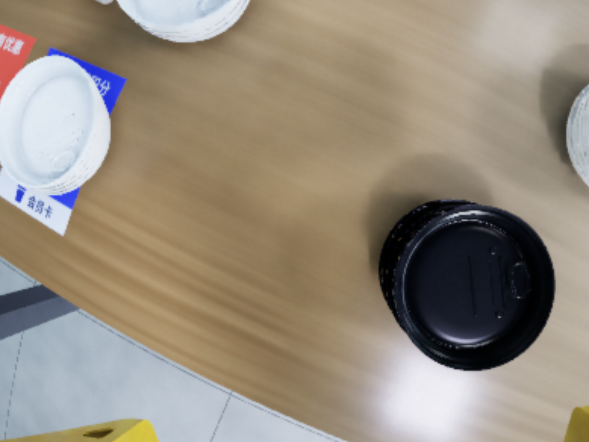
- farther object (pixel (x=317, y=338) | the black lid at (x=492, y=256)): Pixel (x=317, y=338).
- the white lid at (x=44, y=135) z-depth: 27.4cm.
- estimated 3D distance, the black lid at (x=492, y=256) to pixel (x=288, y=267): 12.4cm.
- pixel (x=120, y=229) camera depth: 30.0cm.
- direct distance pixel (x=162, y=364)–the white lid at (x=44, y=135): 128.3cm.
- spatial distance pixel (x=317, y=338) to pixel (x=120, y=229): 15.0cm.
